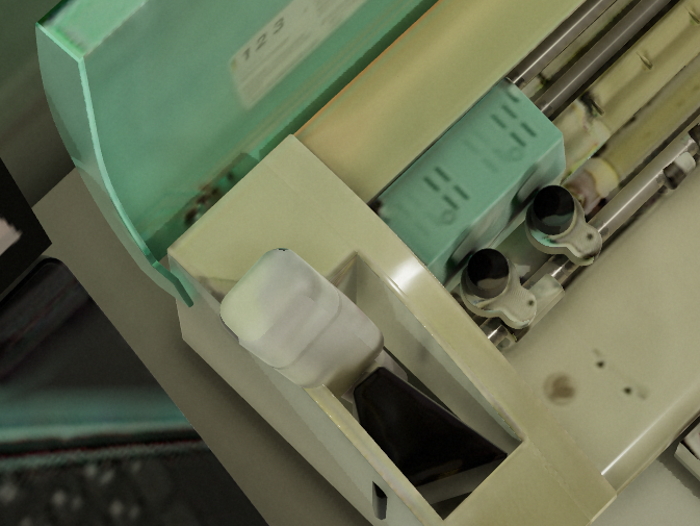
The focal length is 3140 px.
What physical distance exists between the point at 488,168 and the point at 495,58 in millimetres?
46

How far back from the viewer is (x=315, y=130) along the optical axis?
4.154 ft

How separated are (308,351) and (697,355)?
0.208 metres

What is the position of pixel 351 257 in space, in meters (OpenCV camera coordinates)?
(0.000, -0.002, 1.230)

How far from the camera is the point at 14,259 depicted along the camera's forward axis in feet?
3.827

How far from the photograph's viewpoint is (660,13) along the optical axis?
136.7cm

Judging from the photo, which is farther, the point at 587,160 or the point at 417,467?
the point at 587,160

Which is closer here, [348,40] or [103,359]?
[103,359]

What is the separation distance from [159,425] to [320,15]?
0.187m

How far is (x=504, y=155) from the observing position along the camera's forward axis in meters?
1.269

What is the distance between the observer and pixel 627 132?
1.350 m

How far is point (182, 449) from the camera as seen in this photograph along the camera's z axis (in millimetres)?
1215

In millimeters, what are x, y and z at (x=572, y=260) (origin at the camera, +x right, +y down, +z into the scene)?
(92, -1, 1303)

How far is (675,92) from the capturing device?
4.449 feet

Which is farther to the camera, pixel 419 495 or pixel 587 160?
pixel 587 160

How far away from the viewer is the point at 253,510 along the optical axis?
1231 millimetres

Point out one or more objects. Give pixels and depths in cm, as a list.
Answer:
- white bottle [313,347]: 119.1 cm

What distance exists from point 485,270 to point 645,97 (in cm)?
12.2
